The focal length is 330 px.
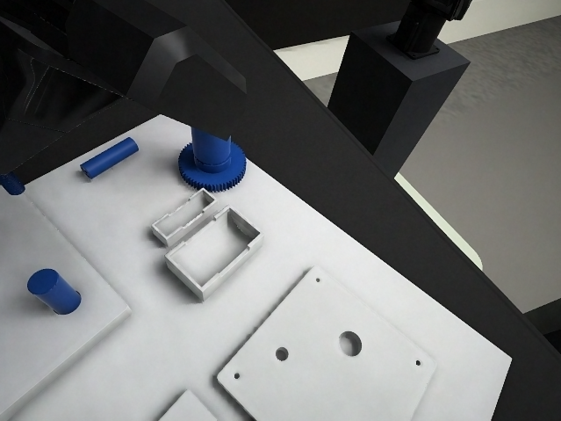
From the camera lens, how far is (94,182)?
11.37 inches

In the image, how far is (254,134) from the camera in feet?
1.183

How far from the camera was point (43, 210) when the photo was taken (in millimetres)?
267

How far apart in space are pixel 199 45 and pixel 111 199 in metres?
0.217

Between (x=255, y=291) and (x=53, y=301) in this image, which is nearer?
(x=53, y=301)

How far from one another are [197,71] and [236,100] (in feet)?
0.099

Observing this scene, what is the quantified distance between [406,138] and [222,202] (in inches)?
17.77

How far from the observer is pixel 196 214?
0.931 feet

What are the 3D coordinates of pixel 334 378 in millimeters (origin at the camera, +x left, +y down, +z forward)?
(-36, 112, 220)

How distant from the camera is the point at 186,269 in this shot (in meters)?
0.254

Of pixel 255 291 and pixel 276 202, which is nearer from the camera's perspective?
pixel 255 291

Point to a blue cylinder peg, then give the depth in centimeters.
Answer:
(60,290), 19.4 centimeters

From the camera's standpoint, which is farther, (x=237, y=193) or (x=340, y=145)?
(x=340, y=145)

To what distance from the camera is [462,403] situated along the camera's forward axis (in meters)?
0.230

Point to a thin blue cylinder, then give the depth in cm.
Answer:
[89, 167], 28.0 cm

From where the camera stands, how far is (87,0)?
0.100 meters

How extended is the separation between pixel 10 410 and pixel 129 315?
2.97 inches

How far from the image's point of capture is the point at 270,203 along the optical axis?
0.995ft

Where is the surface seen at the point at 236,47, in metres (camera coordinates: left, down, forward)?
(0.060, -0.224, 0.452)
